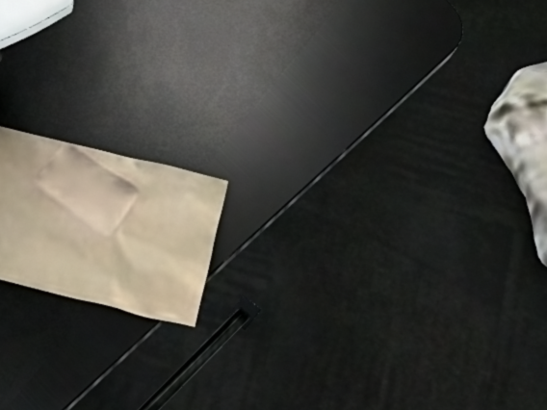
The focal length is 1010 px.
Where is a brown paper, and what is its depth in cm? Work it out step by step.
Location: (23, 230)
Edges: (73, 298), (110, 153)
Size in the image = √((110 − 73)² + (298 − 153)²) = 150 px
Actual size ≈ 10.5 cm
Depth = focal length × actual size / size in the image = 1010 × 10.5 / 150 = 70.7 cm
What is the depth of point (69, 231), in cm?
67.3
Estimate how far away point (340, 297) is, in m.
1.69
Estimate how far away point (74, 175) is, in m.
0.68
